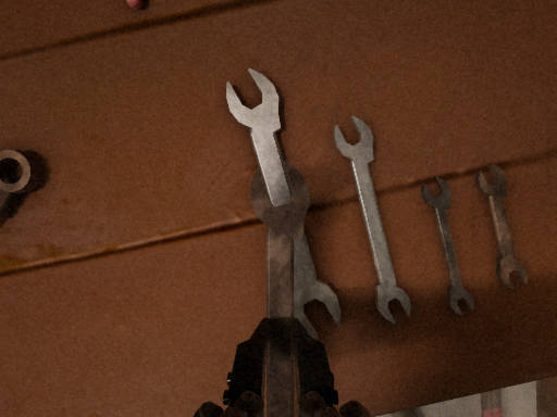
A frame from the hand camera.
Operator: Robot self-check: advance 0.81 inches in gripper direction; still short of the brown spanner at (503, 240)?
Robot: yep
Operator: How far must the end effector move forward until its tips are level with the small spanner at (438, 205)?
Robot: 1.6 inches
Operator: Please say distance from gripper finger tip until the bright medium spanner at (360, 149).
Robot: 4.5 inches
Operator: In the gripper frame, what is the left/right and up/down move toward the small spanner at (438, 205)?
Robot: 4.1 inches right, then 2.2 inches up
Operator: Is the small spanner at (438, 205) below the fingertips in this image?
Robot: nope
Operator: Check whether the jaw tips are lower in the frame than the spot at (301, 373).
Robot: nope
